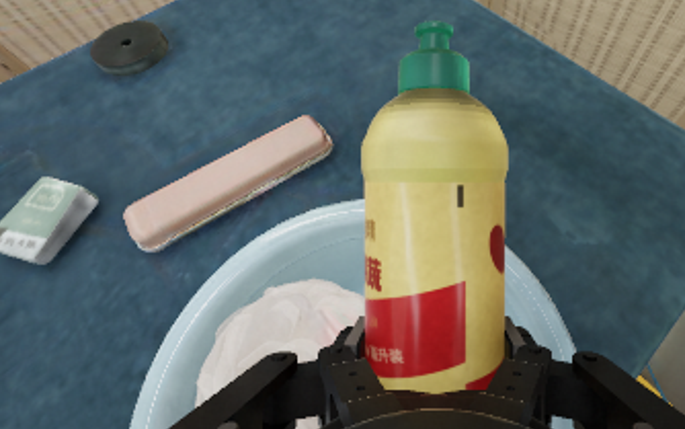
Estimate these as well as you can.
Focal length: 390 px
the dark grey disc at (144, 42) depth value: 0.540 m
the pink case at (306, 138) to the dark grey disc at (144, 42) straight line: 0.274 m
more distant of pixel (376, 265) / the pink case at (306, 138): the pink case at (306, 138)
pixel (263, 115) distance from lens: 0.474 m
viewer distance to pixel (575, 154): 0.365 m
